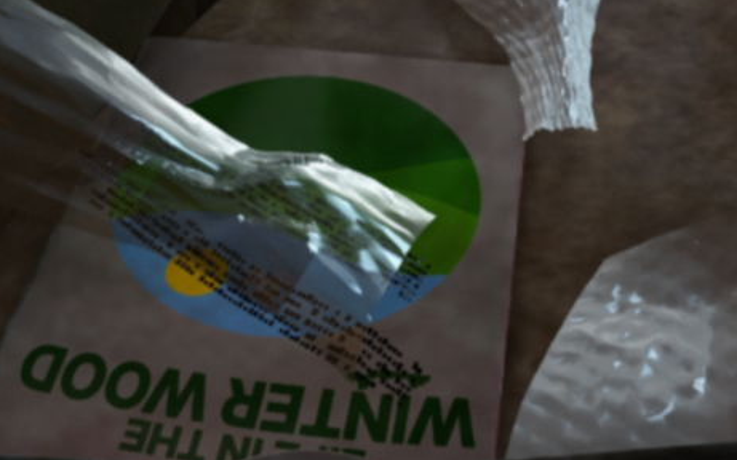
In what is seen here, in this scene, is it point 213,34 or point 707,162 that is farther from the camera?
point 213,34

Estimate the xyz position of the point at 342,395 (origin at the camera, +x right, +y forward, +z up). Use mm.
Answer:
(-8, 332, -49)

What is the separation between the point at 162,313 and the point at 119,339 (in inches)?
0.62

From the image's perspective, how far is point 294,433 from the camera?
0.323 meters

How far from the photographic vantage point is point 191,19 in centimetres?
83.4

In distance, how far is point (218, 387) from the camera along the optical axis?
33.5cm

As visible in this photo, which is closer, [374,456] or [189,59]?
[374,456]

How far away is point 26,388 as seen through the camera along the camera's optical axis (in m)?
0.335

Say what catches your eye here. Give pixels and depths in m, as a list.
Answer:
- clear wrapper (55, 138): 0.315 m

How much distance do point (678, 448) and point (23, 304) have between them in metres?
0.337

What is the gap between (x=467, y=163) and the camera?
1.315ft

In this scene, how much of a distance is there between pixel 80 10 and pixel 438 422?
17.8 cm

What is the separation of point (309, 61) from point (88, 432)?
0.181 metres

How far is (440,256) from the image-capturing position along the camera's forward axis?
1.215ft

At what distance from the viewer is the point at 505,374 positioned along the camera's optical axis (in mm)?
342

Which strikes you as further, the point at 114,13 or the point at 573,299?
the point at 114,13

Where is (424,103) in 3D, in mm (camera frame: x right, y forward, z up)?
(21, 424, 47)

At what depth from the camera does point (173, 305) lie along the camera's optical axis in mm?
357
